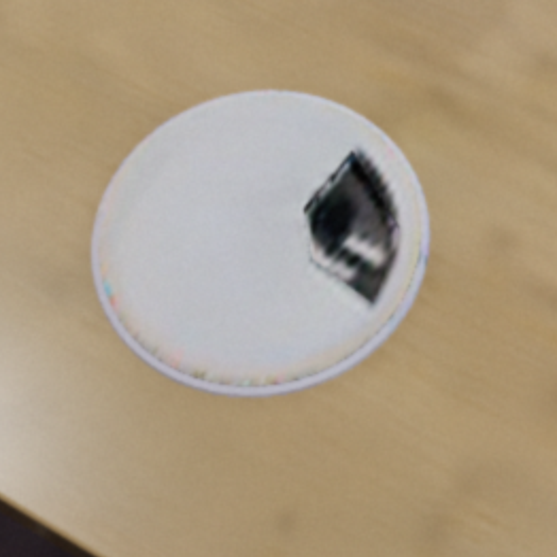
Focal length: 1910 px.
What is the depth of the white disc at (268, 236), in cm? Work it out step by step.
Physical size ≈ 8.9 cm
Endpoints: (106, 291), (413, 189)
Apparent size = √((413 − 106)² + (291 − 189)²) = 324 px
Depth = focal length × physical size / apparent size = 1910 × 8.9 / 324 = 52.5 cm
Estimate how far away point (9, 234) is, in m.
0.53
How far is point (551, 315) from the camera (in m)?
0.52
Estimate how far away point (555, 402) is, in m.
0.51
